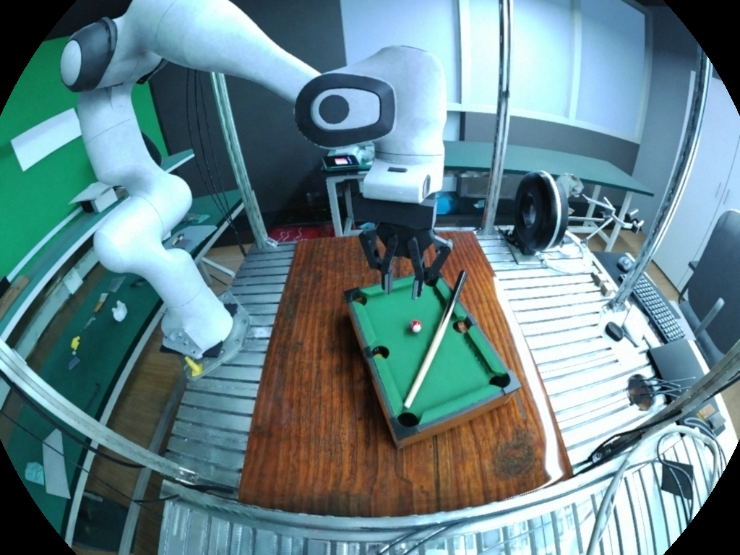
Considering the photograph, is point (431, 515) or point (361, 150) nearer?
point (431, 515)

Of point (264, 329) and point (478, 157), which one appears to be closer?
point (264, 329)

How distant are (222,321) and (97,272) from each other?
3.435 feet

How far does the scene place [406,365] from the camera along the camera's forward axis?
491 millimetres

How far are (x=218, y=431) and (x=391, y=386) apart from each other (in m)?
0.371

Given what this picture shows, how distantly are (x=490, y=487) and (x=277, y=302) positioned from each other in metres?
0.660

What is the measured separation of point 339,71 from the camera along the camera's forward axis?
0.242 metres

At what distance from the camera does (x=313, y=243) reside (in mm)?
924

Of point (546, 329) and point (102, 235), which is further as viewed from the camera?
point (546, 329)

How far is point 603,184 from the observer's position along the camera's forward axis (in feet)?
4.272

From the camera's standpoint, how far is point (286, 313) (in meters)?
0.689

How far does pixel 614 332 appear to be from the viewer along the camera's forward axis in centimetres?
50.5

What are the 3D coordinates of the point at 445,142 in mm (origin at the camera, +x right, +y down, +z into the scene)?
(549, -980, 1810)

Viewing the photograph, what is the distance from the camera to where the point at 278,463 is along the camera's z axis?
1.334 feet

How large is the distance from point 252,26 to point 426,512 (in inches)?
29.53

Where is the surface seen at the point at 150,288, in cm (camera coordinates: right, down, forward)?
(-84.3, 4.3, 83.7)

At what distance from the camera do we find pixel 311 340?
2.044ft
